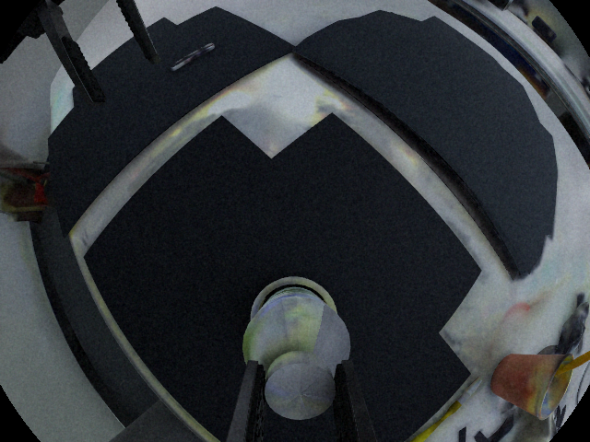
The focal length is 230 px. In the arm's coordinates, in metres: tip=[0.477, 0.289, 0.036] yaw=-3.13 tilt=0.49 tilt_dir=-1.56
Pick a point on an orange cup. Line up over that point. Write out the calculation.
Orange cup: pixel (512, 363)
Where the gripper would land: (299, 372)
Error right in the image: about 0.375 m
Error up in the image: about -0.147 m (as if seen from straight overhead; perspective puts the point's pixel above the landing spot)
Image right, in the arm's axes = (cos(yaw), sin(yaw)) = (cos(-3.13), sin(-3.13)) = (-1.000, -0.012)
Image up, in the arm's axes = (-sin(yaw), cos(yaw)) = (0.012, -1.000)
Move = error right * image right + error up * image up = 0.375 * (-1.000, -0.012) + (-0.147) * (0.012, -1.000) = (-0.377, 0.142) m
Target = tip + move = (0.477, 0.289) + (-0.377, 0.142) = (0.100, 0.431) m
Length of the move = sqrt((-0.377)^2 + 0.142^2) = 0.403 m
Lined up before the move (within 0.02 m)? 0.403 >= 0.02, so no
